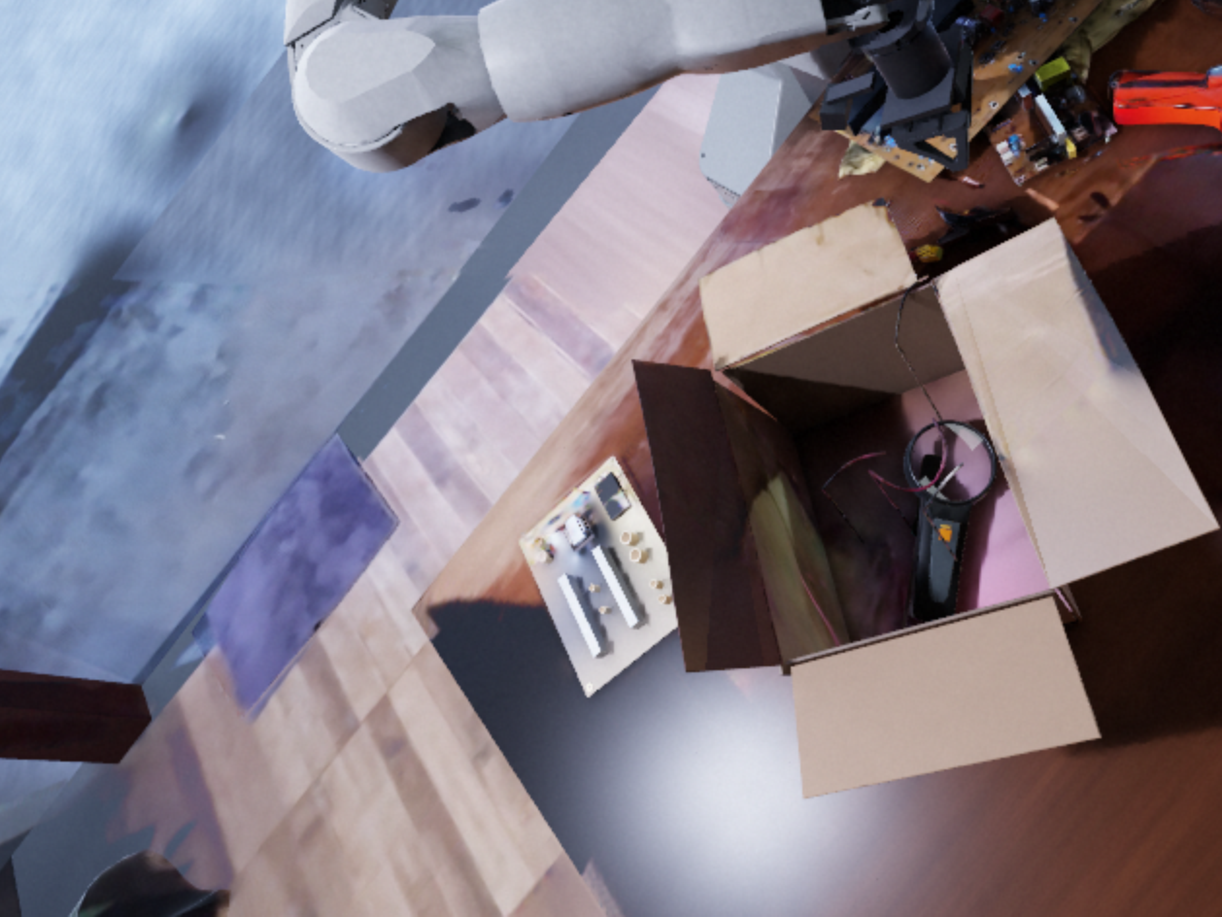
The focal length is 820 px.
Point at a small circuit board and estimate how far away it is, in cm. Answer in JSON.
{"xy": [1065, 123], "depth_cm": 87.8}
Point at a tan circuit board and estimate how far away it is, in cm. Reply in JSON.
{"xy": [599, 597], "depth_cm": 96.0}
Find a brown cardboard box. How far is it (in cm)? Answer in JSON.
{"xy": [1005, 329], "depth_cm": 64.2}
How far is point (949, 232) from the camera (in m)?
0.898
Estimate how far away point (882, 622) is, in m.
0.795
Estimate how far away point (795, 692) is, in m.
0.621
